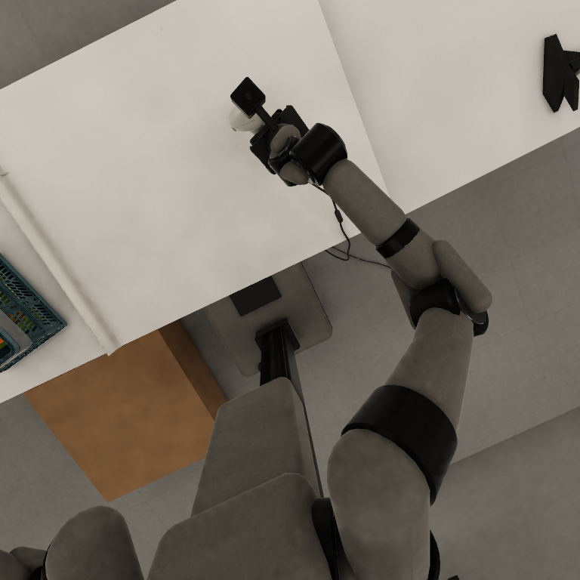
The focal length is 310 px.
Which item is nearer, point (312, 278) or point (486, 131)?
point (486, 131)

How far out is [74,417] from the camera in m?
1.341

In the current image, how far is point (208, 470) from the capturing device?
47.0 centimetres

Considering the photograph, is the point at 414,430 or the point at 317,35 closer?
the point at 414,430

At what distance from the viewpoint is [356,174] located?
414mm

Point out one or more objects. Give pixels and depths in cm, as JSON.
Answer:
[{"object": "table divider", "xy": [71, 284], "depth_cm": 72.9}, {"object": "black scanner stand", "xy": [555, 87], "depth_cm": 74.0}, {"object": "dark teal basket", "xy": [27, 344], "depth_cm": 63.0}]

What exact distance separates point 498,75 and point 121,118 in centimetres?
88.6

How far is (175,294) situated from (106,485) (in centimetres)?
124.2

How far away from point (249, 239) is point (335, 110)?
35.1 centimetres

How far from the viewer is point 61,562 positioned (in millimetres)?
336

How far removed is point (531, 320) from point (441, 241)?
5.552ft

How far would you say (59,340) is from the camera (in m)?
0.769

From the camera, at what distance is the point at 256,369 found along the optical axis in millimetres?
1412

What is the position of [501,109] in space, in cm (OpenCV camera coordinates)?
(52.4, -44.7, 76.9)

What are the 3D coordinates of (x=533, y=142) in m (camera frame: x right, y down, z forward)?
(0.623, -0.377, 0.792)

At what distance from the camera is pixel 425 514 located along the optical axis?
0.236 meters

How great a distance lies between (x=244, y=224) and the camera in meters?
0.740
